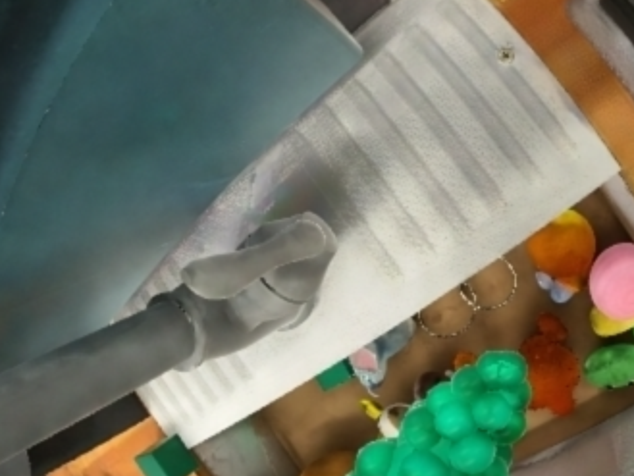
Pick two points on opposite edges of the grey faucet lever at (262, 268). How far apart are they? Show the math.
True size ≈ 3.0 cm
Endpoints: (247, 237), (286, 314)
Apparent size = √((286 - 247)² + (314 - 237)²) = 86 px
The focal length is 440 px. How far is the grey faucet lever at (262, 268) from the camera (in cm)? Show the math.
Depth = focal length × true size / apparent size = 440 × 3.0 / 86 = 15.3 cm
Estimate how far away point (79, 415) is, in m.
0.094
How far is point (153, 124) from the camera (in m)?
0.081
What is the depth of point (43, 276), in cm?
9.5
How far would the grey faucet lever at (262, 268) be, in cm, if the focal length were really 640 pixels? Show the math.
Depth = focal length × true size / apparent size = 640 × 3.0 / 86 = 22.3 cm
